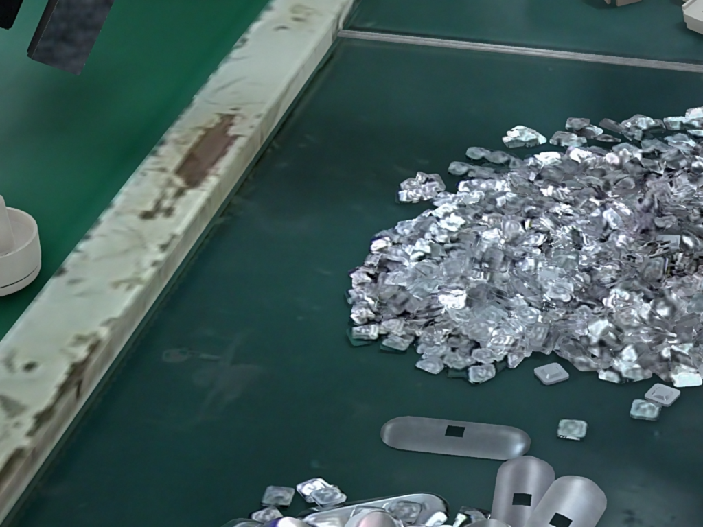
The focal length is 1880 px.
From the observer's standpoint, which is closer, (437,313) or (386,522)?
(386,522)

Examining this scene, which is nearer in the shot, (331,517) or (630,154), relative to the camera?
(331,517)

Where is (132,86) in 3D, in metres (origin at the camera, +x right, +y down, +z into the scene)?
(-0.107, -0.087, 0.926)

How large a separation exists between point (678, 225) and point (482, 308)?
89mm

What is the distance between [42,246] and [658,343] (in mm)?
266

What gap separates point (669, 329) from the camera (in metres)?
0.716

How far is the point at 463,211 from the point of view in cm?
78.9

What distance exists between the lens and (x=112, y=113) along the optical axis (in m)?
0.902

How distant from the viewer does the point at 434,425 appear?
0.675 m

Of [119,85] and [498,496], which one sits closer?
[498,496]

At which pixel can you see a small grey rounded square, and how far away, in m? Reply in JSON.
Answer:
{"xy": [546, 372], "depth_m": 0.702}

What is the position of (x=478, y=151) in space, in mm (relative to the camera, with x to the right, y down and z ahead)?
(57, -50, 850)

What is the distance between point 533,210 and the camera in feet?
2.539

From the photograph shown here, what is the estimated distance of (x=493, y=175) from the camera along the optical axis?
83.1 centimetres

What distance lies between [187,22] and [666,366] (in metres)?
0.387

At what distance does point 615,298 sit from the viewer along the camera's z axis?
2.377ft

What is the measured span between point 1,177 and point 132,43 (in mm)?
145

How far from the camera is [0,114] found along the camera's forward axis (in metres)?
0.906
